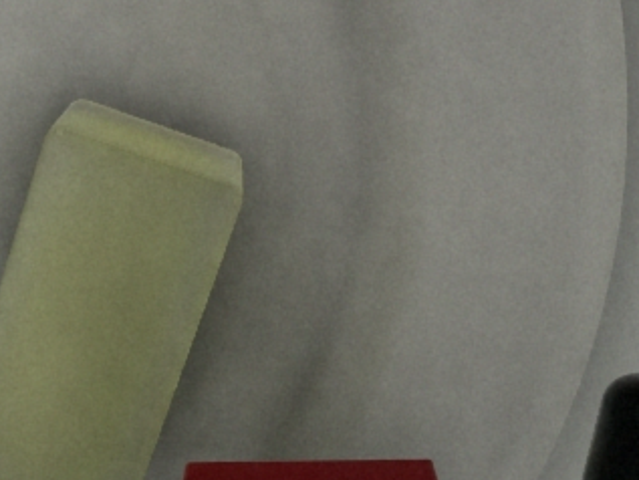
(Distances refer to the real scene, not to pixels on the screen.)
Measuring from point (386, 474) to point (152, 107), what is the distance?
0.190ft

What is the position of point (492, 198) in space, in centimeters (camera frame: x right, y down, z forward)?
(1.8, -0.4, 13.4)

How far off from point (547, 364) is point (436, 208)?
21 mm

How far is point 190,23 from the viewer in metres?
0.136

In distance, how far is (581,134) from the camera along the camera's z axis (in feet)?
0.427

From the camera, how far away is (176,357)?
0.407 ft

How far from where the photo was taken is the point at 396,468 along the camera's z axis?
0.098m

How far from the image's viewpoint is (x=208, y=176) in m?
0.121

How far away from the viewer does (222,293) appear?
144 mm

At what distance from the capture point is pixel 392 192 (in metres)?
0.141

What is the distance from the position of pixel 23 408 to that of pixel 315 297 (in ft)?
0.125

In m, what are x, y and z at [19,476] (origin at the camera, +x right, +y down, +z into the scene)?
(-0.031, 0.024, 0.126)

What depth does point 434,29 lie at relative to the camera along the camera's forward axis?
0.430 ft

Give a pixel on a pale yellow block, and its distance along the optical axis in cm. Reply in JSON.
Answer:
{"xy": [95, 390], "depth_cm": 12.4}

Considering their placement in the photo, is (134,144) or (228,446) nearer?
(134,144)

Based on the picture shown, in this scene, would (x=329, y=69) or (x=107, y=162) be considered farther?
(x=329, y=69)
